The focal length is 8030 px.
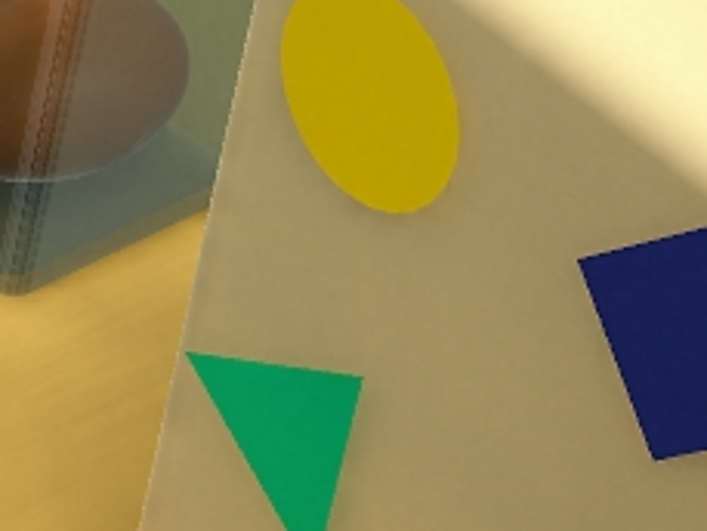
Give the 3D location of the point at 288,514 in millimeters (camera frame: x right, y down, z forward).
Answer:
(-9, 35, 1131)

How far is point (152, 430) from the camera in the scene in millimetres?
1263

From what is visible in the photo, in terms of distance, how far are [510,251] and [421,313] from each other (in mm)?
23

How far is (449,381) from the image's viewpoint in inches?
43.22

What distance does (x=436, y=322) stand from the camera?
3.595 feet

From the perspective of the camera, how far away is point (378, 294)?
1.10 m

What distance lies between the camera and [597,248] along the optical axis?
106.7 cm

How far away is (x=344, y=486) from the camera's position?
112.2 cm

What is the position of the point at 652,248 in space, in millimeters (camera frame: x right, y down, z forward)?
(39, -2, 1057)

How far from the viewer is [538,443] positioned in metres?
1.09

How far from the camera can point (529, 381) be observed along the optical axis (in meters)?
1.09

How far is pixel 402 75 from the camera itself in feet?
3.55

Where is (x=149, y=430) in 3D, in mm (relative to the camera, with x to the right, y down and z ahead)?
(-32, 26, 1263)

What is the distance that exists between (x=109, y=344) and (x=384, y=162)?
0.636ft
